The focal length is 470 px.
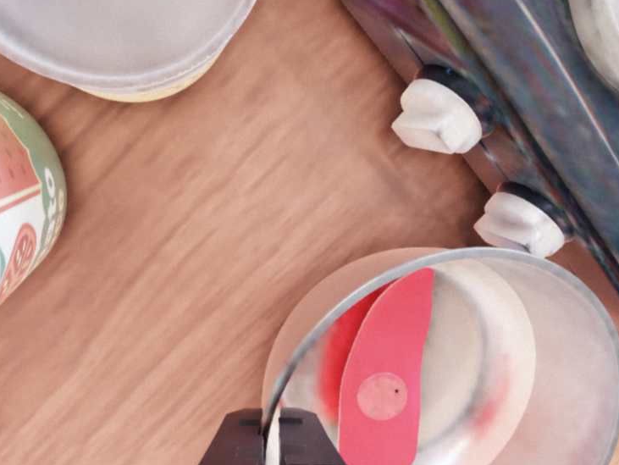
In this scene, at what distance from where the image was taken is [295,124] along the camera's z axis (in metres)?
0.16

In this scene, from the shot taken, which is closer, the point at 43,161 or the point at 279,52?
the point at 43,161

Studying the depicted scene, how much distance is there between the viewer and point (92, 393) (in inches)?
6.20

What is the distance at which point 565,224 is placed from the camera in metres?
0.15

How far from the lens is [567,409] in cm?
17.2

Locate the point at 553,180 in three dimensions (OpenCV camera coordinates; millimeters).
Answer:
(71, -15, 147)

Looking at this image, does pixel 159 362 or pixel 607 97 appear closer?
pixel 607 97

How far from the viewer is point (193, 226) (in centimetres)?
15.6

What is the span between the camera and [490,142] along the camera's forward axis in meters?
0.15

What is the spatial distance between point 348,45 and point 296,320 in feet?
0.30

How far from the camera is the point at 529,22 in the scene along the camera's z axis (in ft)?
0.41

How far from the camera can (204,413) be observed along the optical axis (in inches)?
6.74

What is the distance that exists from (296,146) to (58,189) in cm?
7.6

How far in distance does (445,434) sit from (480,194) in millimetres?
100

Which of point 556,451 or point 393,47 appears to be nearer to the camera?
point 393,47

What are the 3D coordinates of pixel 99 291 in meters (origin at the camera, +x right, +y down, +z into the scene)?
(-0.070, 0.020, 0.151)

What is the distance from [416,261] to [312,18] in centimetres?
8.5
